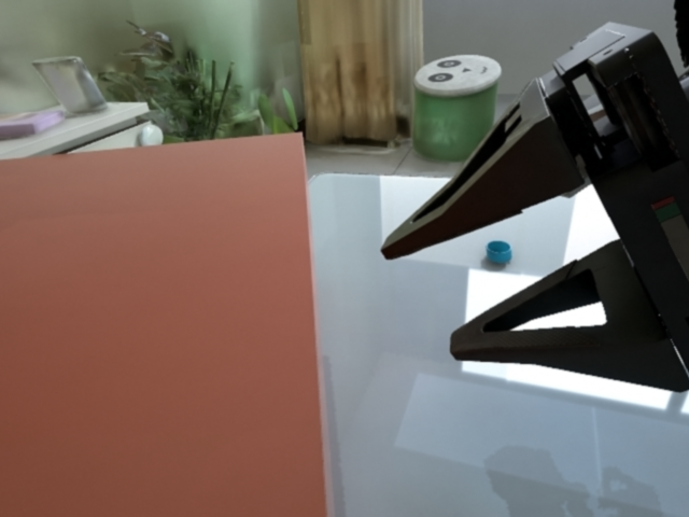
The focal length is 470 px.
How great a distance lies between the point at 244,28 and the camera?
170.1 centimetres

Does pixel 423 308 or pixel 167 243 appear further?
pixel 423 308

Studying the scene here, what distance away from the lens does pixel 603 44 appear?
0.405 ft

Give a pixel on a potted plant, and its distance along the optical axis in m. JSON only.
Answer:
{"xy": [150, 91], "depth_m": 1.112}

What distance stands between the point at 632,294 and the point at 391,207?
345mm

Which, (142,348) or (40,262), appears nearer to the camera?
(142,348)

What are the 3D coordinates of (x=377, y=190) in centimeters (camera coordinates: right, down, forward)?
(3.7, -7.7, 53.3)

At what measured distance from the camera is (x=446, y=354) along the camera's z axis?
0.293m

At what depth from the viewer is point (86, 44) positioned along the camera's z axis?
1.137m

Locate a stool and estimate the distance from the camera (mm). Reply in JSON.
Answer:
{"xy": [449, 91], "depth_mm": 1682}

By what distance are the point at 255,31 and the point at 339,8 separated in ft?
1.056

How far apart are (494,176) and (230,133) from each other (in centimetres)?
159.3

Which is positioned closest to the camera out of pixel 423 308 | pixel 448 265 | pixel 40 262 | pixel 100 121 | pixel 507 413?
pixel 40 262

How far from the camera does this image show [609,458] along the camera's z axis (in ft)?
0.728

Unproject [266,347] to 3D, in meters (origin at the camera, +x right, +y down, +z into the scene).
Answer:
(-0.021, 0.025, 0.132)

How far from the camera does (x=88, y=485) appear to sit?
0.325 feet

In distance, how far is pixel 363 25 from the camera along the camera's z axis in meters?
1.783

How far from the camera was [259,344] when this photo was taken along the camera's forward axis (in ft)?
0.437

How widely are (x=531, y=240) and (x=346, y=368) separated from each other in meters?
0.218
